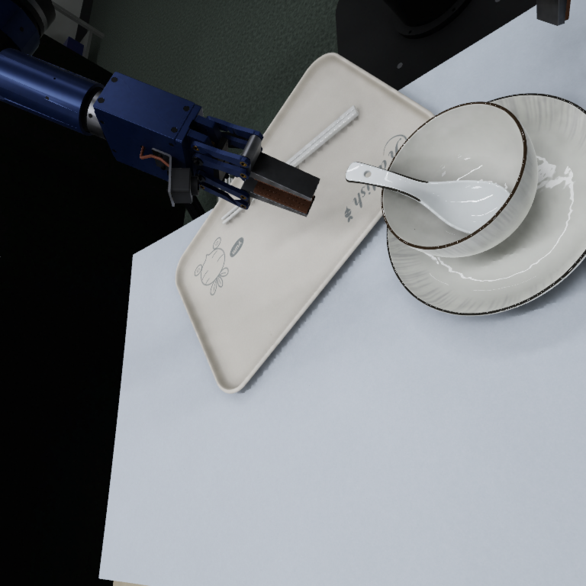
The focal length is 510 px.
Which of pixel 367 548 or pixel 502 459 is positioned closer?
pixel 502 459

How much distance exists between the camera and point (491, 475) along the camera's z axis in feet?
1.21

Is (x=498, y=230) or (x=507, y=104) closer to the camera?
(x=498, y=230)

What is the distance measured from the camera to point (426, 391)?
0.42m

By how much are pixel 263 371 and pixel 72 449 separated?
1.34m

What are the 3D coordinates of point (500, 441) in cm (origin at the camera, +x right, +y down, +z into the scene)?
(15.2, 10.9, 37.1)

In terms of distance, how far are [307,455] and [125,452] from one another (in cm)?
36.4

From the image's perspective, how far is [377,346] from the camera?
0.47 m

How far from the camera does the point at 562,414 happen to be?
0.35 meters

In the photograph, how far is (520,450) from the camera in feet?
1.18

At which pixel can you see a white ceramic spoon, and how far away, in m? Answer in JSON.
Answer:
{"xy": [468, 211], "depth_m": 0.403}

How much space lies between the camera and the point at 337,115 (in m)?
0.60

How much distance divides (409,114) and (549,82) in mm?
135

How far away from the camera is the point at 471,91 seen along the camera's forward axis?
47.5 cm

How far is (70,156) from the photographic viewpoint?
1.91m

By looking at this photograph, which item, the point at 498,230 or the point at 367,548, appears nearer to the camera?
the point at 498,230

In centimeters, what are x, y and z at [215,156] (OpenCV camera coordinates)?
(-6.5, -11.4, 42.2)

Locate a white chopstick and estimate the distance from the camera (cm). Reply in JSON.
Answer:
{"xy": [311, 150], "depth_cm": 60.6}

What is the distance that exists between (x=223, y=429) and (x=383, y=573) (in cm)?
25.5
